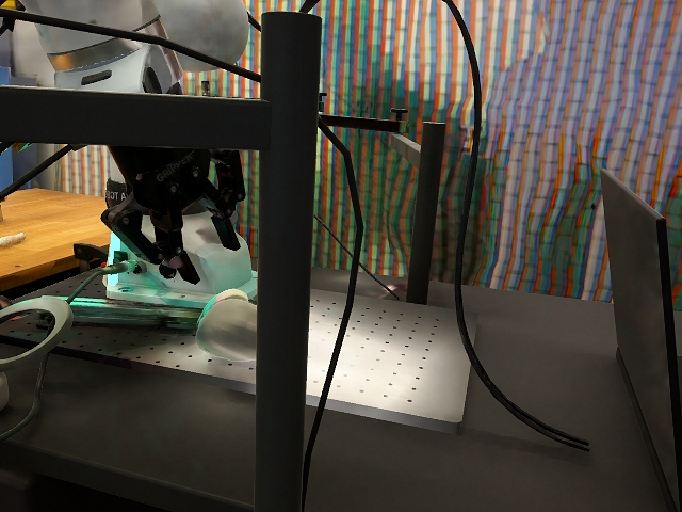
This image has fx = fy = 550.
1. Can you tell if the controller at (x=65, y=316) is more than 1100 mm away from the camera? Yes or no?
no
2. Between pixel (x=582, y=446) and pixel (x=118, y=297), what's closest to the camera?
pixel (x=582, y=446)
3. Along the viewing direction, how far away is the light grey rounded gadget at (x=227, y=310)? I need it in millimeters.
563 mm
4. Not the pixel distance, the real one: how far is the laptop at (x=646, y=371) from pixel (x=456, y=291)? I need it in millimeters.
180 mm
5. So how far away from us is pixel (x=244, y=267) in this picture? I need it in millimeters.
739 mm
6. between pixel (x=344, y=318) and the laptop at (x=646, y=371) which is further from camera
the laptop at (x=646, y=371)
